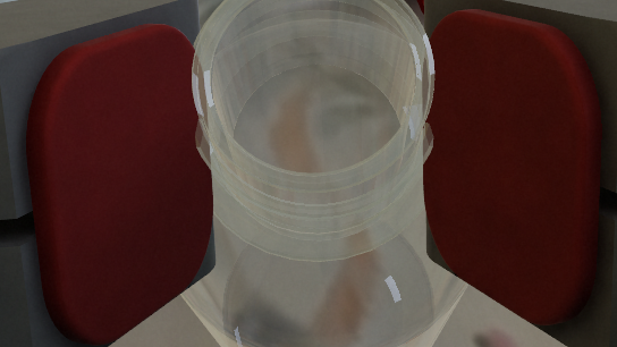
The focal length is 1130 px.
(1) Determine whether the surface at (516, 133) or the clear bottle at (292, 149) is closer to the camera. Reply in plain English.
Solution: Should be the surface at (516, 133).
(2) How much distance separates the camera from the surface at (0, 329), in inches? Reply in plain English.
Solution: Looks like 4.2 inches.
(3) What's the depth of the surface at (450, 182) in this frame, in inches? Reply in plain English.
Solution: Around 5.1 inches.
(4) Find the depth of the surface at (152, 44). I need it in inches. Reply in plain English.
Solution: It's roughly 4.7 inches from the lens.
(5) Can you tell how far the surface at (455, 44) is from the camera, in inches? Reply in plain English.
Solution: Depth: 4.8 inches.
